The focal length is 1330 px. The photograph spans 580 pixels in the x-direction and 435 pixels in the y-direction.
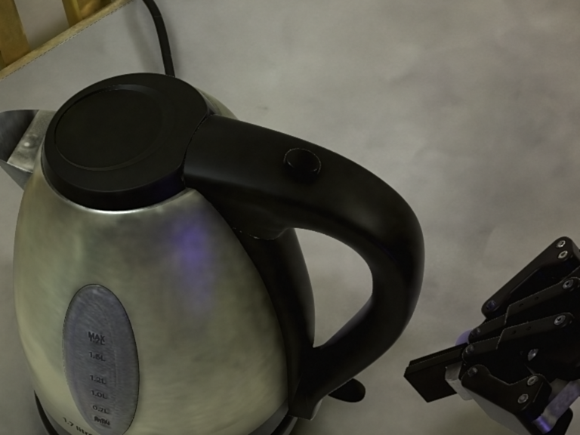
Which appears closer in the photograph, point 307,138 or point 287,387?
point 287,387

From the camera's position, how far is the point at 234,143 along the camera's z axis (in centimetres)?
61.1

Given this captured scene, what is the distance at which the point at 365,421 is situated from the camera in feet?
2.55

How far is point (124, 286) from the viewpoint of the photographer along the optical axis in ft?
2.03

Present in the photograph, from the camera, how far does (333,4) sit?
100.0cm

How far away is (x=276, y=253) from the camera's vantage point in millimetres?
645

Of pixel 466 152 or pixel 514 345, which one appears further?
pixel 466 152

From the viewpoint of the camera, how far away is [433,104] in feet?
3.07

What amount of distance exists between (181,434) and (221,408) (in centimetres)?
2.6

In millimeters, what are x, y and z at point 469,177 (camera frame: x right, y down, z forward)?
(121, -27, 894)

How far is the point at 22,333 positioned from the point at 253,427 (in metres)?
0.13

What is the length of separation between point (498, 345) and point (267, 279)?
0.12m

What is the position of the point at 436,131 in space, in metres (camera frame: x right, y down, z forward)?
(0.102, -0.059, 0.920)

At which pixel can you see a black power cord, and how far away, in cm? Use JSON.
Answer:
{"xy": [152, 10], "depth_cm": 96.9}

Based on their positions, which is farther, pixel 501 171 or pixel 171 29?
pixel 171 29

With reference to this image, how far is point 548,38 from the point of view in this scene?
3.208ft

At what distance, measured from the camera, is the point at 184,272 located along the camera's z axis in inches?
24.33

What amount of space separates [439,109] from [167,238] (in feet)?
1.22
